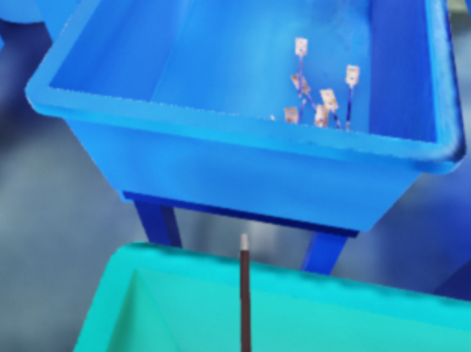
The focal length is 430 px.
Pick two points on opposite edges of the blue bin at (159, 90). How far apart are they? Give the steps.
True size ≈ 29.8 cm
Edges: (28, 99), (460, 99)
Size in pixels = 460 - 28 = 432 px
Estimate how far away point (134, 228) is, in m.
0.834
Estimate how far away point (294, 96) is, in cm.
49.4
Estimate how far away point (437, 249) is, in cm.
80.8
